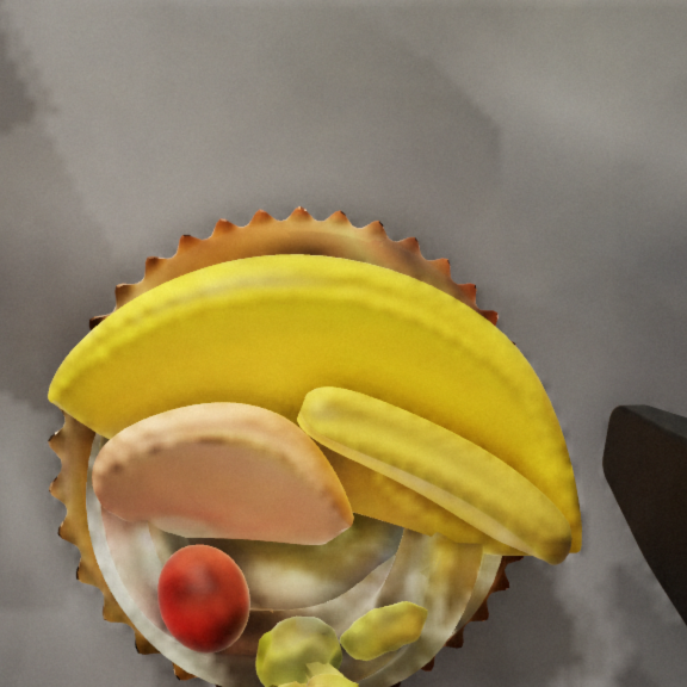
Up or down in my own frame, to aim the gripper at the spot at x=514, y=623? down
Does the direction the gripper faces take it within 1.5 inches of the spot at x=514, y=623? no
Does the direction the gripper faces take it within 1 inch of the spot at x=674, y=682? no
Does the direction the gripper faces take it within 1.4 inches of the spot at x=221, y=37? no
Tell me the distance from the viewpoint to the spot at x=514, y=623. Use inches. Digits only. 5.9
